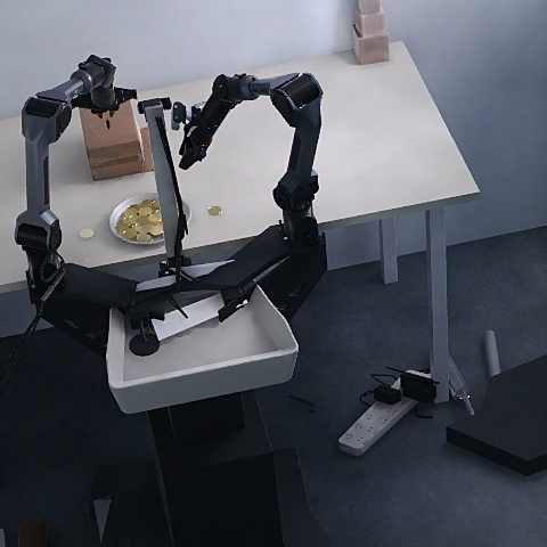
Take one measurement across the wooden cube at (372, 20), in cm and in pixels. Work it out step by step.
Real size ~ 7.9 cm
Endpoints: (355, 21), (384, 20)
Size in pixels = sqrt((384 - 355)**2 + (21 - 20)**2) = 29 px
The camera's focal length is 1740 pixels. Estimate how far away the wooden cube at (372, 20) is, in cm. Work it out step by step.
Distance from the camera = focal length * real size / size in pixels = 1740 * 7.9 / 29 = 474.0 cm
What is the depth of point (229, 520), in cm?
405.1
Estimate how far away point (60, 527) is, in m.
4.500
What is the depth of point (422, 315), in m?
4.966
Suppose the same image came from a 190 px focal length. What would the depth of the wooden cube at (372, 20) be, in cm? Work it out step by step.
Distance from the camera = focal length * real size / size in pixels = 190 * 7.9 / 29 = 51.8 cm
